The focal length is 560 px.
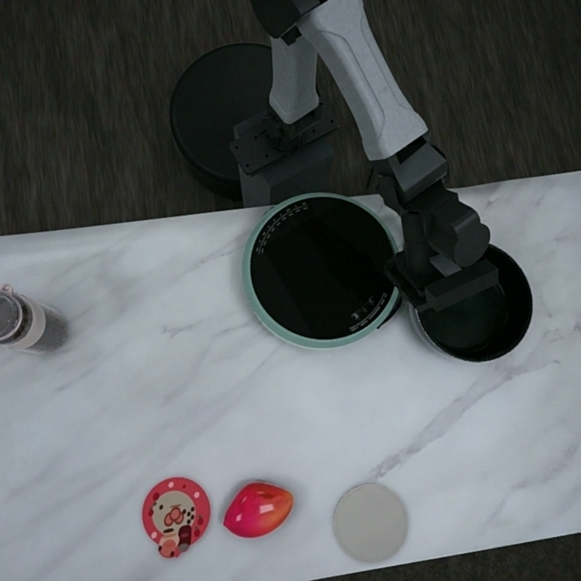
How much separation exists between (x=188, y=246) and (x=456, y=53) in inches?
54.47

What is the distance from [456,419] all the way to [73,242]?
2.435ft

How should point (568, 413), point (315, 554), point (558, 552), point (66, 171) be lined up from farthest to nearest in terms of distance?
point (66, 171), point (558, 552), point (568, 413), point (315, 554)

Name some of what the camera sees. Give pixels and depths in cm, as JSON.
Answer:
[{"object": "induction cooker", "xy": [317, 306], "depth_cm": 92.4}, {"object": "clear bottle", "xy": [44, 327], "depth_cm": 86.6}, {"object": "red round coaster", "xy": [183, 507], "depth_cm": 92.0}]

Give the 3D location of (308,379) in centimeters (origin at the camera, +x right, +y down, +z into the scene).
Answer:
(3.1, 15.3, 97.1)

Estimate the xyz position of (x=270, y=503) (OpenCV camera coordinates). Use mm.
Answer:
(-31, 334, 882)

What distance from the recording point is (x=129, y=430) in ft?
3.096

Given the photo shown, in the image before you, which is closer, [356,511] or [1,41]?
[356,511]

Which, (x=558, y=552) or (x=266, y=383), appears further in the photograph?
(x=558, y=552)

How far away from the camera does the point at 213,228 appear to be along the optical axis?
102.0 centimetres

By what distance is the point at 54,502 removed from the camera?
91.8 centimetres

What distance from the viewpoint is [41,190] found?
176.8 centimetres

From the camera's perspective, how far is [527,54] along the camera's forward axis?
75.79 inches

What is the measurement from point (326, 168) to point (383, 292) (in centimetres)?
31.1

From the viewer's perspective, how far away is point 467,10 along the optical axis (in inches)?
76.74

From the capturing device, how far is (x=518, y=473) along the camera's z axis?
0.954 metres

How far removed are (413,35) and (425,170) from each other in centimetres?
147.1

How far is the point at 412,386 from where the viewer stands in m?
0.975
